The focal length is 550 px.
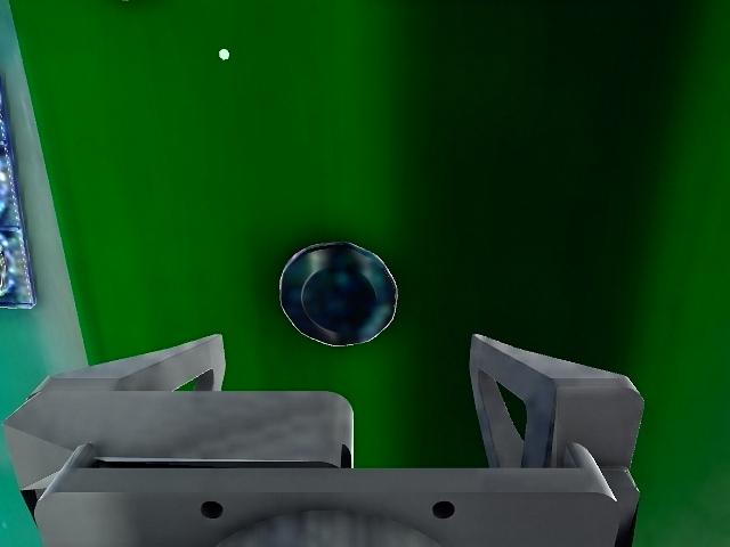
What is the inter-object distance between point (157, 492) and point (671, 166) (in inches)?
9.30

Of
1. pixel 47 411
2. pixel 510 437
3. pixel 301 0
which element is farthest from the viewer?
pixel 301 0

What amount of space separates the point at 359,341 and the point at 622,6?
0.172m

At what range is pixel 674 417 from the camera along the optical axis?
288 millimetres

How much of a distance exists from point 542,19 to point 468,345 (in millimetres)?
144

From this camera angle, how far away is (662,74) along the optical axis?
225 mm

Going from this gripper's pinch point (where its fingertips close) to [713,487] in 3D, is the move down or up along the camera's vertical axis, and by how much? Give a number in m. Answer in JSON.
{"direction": "down", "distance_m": 0.090}

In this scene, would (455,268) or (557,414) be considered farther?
(455,268)

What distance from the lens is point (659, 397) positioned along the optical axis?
28.3cm

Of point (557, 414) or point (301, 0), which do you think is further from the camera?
point (301, 0)

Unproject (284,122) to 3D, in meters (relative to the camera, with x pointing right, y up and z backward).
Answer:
(-0.033, 0.061, -0.225)

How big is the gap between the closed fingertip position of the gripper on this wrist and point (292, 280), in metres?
0.050

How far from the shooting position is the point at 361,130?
0.228m

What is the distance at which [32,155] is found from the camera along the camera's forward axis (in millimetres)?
226

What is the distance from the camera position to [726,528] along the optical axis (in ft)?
1.045

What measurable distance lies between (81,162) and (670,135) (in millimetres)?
245

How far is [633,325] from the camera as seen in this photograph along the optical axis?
267 millimetres

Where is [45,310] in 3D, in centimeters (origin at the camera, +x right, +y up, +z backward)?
(-14.5, -1.7, -25.1)

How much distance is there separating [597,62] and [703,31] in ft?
0.139

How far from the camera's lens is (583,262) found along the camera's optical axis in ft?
0.832

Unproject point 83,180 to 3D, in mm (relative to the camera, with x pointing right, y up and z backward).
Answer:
(-117, 39, -230)

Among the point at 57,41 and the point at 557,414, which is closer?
the point at 557,414

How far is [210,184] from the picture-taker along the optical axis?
23.3cm

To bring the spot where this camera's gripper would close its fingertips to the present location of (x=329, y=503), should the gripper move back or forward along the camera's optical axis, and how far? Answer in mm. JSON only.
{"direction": "back", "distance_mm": 106}

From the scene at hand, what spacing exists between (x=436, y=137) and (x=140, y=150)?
0.121 metres

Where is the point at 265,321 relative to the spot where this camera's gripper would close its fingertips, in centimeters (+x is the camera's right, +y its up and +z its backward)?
(-4.0, 0.5, -5.7)

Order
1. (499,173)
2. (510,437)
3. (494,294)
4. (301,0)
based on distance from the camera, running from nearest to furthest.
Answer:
1. (510,437)
2. (301,0)
3. (499,173)
4. (494,294)
